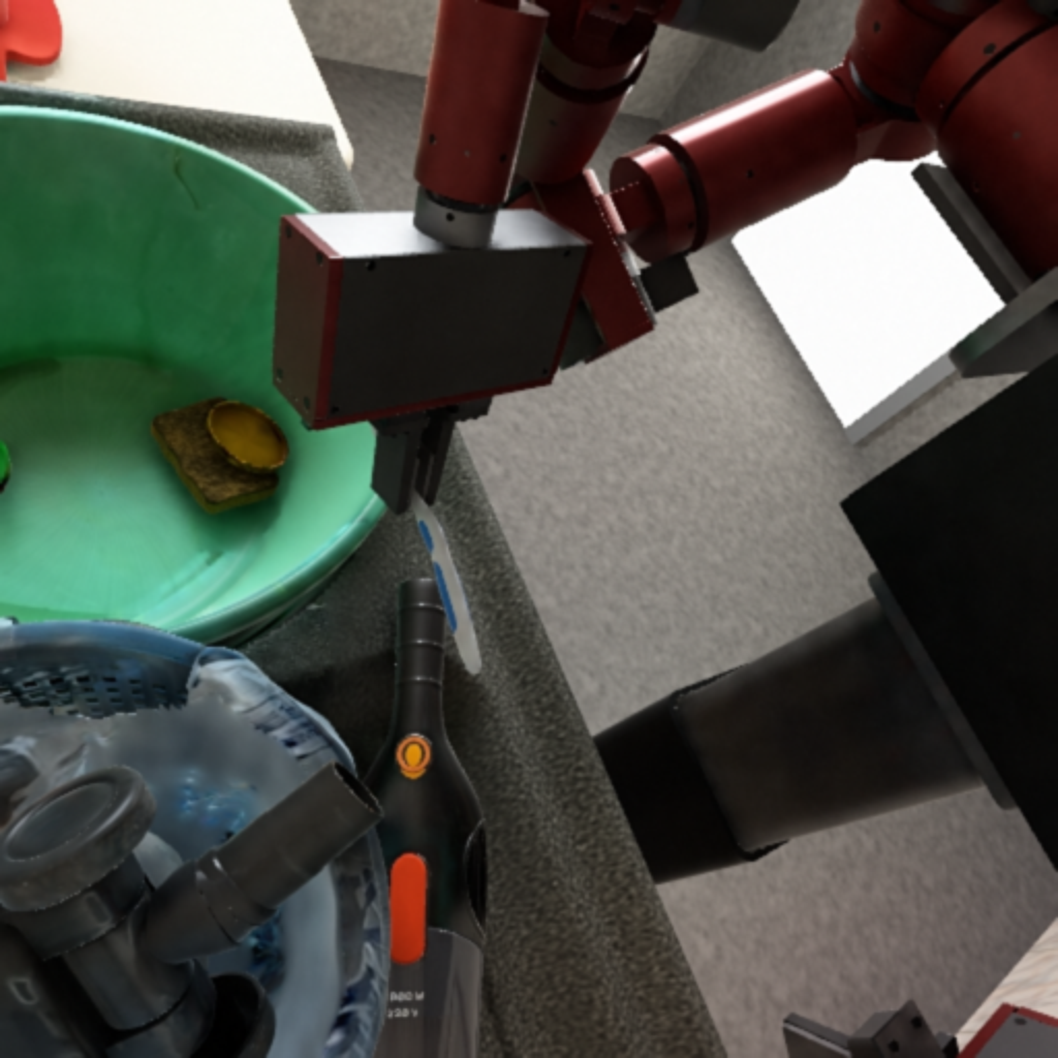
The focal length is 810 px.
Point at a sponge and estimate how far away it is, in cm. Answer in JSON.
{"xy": [191, 457], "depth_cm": 71.0}
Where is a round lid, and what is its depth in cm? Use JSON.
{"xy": [228, 430], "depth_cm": 73.3}
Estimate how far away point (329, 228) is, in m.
0.342
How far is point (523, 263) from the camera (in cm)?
38.7
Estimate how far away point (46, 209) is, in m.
0.664
